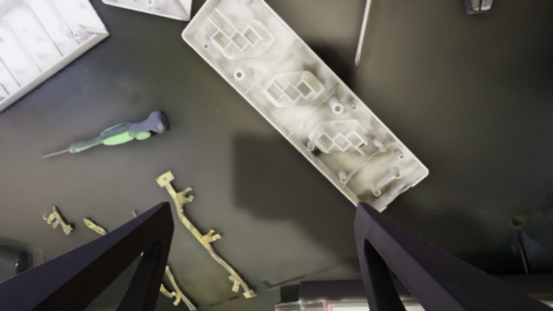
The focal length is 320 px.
Query: Relative to the camera, is the small yellowish clip @ (x=68, y=231) nearer than the small screwdriver @ (x=140, y=127)? (yes/no)
Result: no
Query: Relative to the camera, is the metal contact strip @ (x=192, y=309) nearer than the spot at pixel (x=459, y=49)? (yes/no)
Result: no
Query: Relative to the camera, is the spot at pixel (x=174, y=267) nearer than the spot at pixel (x=441, y=224)? (yes/no)
Result: no
Query: Relative to the camera, is the spot at pixel (x=121, y=281) nearer than the yellowish contact strip @ (x=165, y=178)? (yes/no)
Result: no
Query: How much distance separates the camera from the spot at pixel (x=409, y=192)? Tell me briefly.
Result: Somewhere near 10.6 in.
Query: Guess how far the spot at pixel (x=240, y=200) is from the lens. Answer in a sentence.
Result: It's 11.5 in away.
